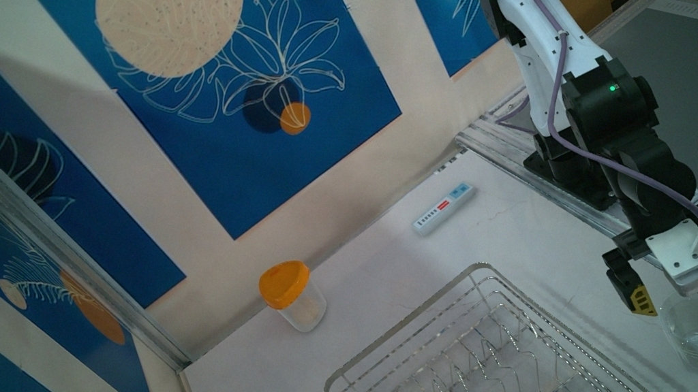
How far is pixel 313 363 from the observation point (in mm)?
1158

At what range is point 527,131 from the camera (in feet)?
4.16

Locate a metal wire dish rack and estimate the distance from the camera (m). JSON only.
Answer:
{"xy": [469, 269], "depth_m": 0.996}

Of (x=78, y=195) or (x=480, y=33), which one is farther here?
(x=480, y=33)

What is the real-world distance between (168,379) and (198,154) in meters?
0.42

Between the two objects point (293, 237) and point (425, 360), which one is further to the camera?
point (293, 237)

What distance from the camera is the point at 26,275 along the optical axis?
38.30 inches

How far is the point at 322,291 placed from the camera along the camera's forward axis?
127.8 centimetres

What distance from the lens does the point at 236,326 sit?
4.553 feet

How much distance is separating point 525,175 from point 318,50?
44.7 centimetres

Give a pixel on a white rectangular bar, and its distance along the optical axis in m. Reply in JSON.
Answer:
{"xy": [439, 215], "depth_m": 1.250}

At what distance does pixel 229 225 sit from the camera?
4.214 ft

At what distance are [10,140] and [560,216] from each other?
0.90 m

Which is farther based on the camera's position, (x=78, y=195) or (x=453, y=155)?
(x=453, y=155)

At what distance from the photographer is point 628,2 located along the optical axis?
1486mm

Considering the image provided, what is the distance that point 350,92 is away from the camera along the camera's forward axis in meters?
1.28

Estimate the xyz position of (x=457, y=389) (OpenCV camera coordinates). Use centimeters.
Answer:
(16.0, 28.7, 99.4)

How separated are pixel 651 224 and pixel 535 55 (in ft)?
1.04

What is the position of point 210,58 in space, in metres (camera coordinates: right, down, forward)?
(-0.235, -0.233, 1.138)
